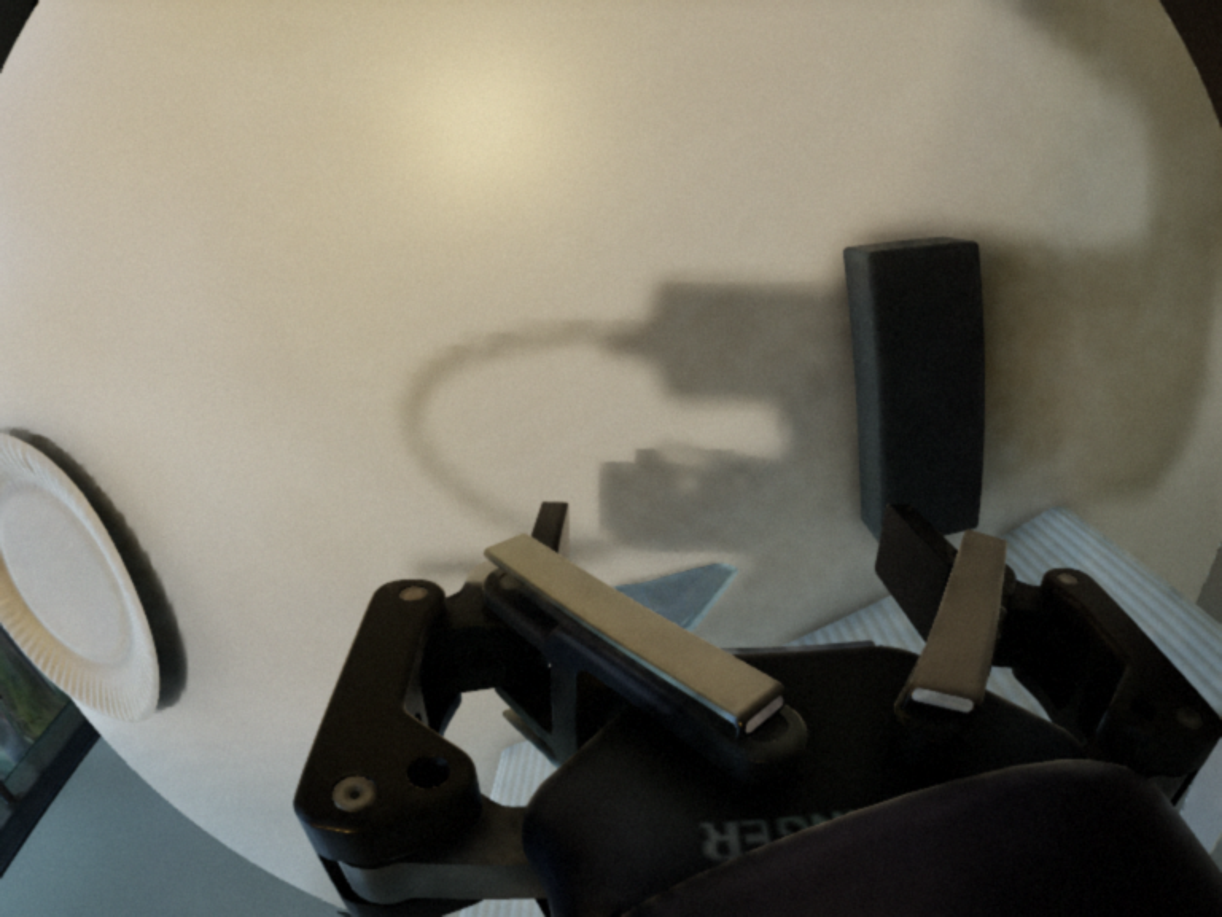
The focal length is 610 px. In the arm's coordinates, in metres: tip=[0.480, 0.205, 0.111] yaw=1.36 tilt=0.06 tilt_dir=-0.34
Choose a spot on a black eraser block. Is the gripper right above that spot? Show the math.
Black eraser block: at (907, 451)
Where the gripper would land: (691, 417)
Error right in the image ~ 0.084 m
Error up in the image ~ -0.001 m
Image right, in the arm's axes = (cos(yaw), sin(yaw)) = (cos(1.36), sin(1.36)) = (0.209, 0.978)
Image up, in the arm's axes = (-sin(yaw), cos(yaw)) = (-0.978, 0.209)
Move = error right * image right + error up * image up = 0.084 * (0.209, 0.978) + (-0.001) * (-0.978, 0.209) = (0.019, 0.082) m
Goal = tip + move = (0.480, 0.205) + (0.019, 0.082) = (0.499, 0.287) m
Distance to move = sqrt(0.019**2 + 0.082**2) = 0.084 m
Lined up (within 0.02 m)? 0.084 >= 0.02, so no
